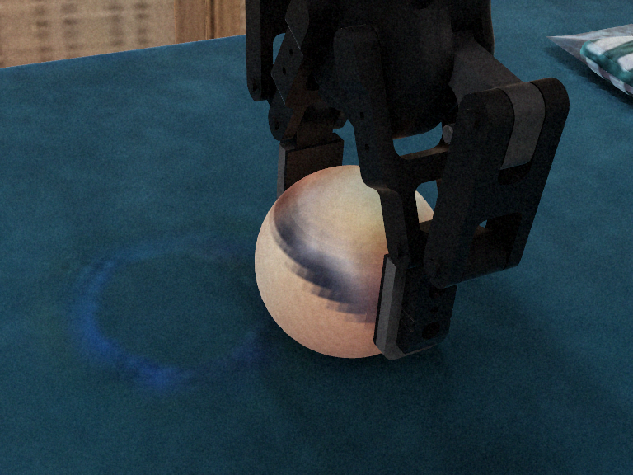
Pixel (548,39) is how far from the camera?
A: 58.2cm
B: 115.4cm
A
Camera-wise, pixel (95,416) or pixel (162,47), which is closer?
A: pixel (95,416)
B: pixel (162,47)
A
depth from camera for pixel (104,2)
A: 77.7cm
B: 142.2cm
C: 42.5cm
A
Tell me the distance from the viewpoint to pixel (0,451).
A: 29.9cm
B: 57.3cm
A
